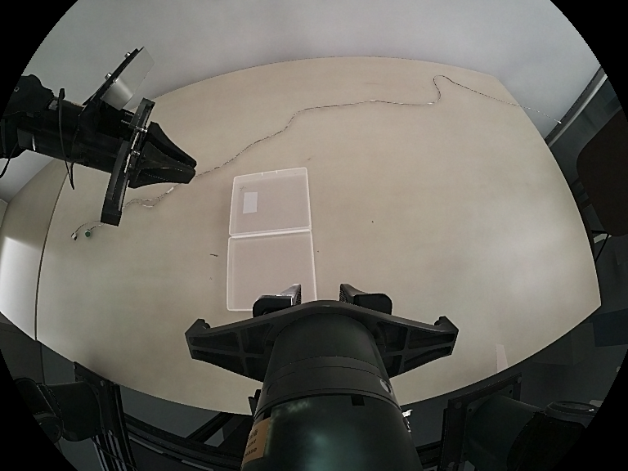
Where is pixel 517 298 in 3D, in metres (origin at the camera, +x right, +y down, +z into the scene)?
(0.300, 0.092, 0.237)

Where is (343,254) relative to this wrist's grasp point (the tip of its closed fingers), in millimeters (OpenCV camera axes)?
(31, -31, 76)

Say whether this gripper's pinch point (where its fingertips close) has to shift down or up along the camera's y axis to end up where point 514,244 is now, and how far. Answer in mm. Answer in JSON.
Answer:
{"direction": "up", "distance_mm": 40}

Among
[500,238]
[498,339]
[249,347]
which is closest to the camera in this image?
[249,347]

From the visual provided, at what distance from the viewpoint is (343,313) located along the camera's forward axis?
10.9 cm

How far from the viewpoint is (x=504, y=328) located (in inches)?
8.86

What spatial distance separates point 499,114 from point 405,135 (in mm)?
311

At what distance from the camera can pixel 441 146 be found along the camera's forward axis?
0.332 meters

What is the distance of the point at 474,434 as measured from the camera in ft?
0.476

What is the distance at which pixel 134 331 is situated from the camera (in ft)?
0.841

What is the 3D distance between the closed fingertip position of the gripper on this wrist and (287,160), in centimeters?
21.9

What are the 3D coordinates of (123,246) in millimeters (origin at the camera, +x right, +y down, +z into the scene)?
(-334, 19, 307)

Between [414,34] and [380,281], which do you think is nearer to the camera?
[380,281]

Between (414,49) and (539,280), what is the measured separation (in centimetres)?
58.6

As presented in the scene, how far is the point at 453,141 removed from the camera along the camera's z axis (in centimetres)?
33.5

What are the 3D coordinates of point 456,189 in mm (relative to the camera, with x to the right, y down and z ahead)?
(219, -71, 302)

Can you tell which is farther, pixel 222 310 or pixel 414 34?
pixel 414 34

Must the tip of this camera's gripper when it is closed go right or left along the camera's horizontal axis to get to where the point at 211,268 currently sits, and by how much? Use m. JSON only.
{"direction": "left", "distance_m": 0.143}

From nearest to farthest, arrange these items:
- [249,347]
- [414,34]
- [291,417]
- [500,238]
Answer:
[291,417] < [249,347] < [500,238] < [414,34]

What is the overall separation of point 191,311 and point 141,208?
222 millimetres

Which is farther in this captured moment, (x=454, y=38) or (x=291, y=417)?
(x=454, y=38)

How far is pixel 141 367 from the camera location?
237 millimetres

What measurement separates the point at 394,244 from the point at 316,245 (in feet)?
0.325

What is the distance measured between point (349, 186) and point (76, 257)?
0.584 m

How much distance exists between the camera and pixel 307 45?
1.367ft

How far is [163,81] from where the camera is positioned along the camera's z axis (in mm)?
428

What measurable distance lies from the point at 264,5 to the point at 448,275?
0.608 metres
